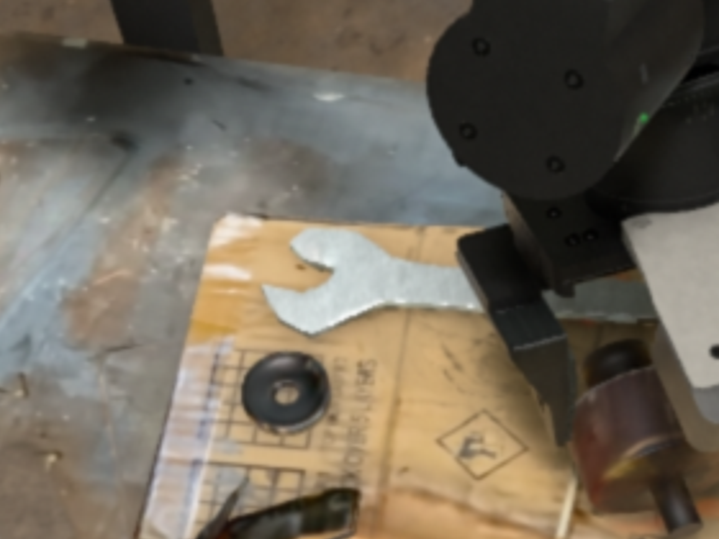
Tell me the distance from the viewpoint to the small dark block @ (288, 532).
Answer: As far as I can tell, the small dark block @ (288, 532) is 54.4 centimetres from the camera.
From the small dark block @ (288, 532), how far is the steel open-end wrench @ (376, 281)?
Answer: The straight-line distance between the small dark block @ (288, 532) and the steel open-end wrench @ (376, 281) is 13.7 centimetres.
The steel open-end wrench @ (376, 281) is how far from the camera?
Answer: The steel open-end wrench @ (376, 281) lies at roughly 61.6 centimetres from the camera.
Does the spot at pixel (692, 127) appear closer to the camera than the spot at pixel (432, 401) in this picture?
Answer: yes
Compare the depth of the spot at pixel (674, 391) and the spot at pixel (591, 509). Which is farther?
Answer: In this photo, of the spot at pixel (674, 391) and the spot at pixel (591, 509), the more distant one is the spot at pixel (591, 509).
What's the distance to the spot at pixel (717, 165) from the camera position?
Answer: From the lens, the spot at pixel (717, 165) is about 41.1 centimetres away.
